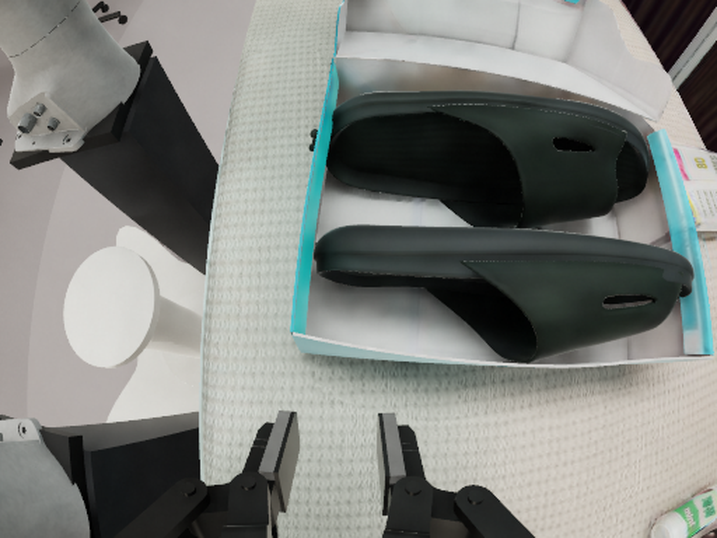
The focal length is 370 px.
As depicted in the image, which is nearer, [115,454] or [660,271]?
[660,271]

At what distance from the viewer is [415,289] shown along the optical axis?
0.304m

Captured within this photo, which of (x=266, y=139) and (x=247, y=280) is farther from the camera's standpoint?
(x=266, y=139)

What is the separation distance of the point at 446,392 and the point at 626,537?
0.265 meters

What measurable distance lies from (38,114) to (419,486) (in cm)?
49.7

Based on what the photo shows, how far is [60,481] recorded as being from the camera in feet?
0.727

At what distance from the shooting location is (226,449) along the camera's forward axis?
0.876ft

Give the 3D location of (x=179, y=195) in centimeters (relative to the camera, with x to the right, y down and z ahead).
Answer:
(-28.3, -11.6, 53.1)

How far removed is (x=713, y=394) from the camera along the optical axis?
0.268 m

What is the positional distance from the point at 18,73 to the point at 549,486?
683mm

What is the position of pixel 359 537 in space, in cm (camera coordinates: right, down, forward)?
(0.1, 21.8, 24.6)

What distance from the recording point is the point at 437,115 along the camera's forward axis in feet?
0.847

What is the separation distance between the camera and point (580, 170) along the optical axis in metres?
0.241

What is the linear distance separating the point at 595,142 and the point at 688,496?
0.395 m

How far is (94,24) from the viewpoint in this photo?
0.276 meters

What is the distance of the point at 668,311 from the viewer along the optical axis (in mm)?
194

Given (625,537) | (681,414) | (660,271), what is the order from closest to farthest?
1. (660,271)
2. (625,537)
3. (681,414)

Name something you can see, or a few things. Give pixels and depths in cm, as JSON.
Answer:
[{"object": "dark sandal", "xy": [539, 157], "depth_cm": 23.0}]
